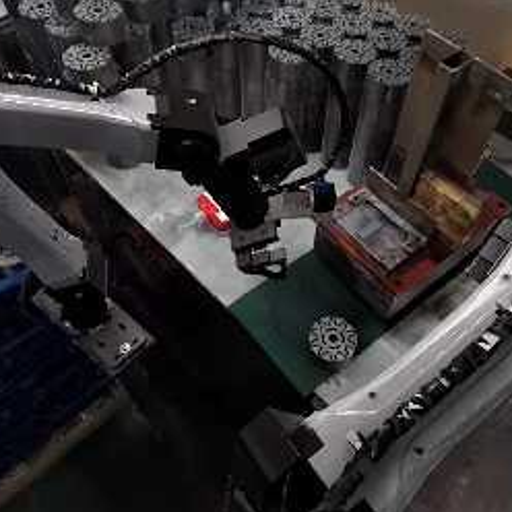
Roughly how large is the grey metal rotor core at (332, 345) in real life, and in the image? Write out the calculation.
Physical span ≈ 8.2 cm
Opposite edges: (332, 317), (332, 371)
Span in pixels = 371 - 317 = 54 px
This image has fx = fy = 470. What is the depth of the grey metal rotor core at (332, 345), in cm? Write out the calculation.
Distance from the camera = focal length * physical span / span in pixels = 470 * 8.2 / 54 = 71.4 cm
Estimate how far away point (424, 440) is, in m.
0.224
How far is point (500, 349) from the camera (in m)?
0.228
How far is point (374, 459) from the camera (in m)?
0.213
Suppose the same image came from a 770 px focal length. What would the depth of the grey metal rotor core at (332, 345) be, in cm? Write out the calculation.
Distance from the camera = focal length * physical span / span in pixels = 770 * 8.2 / 54 = 116.9 cm
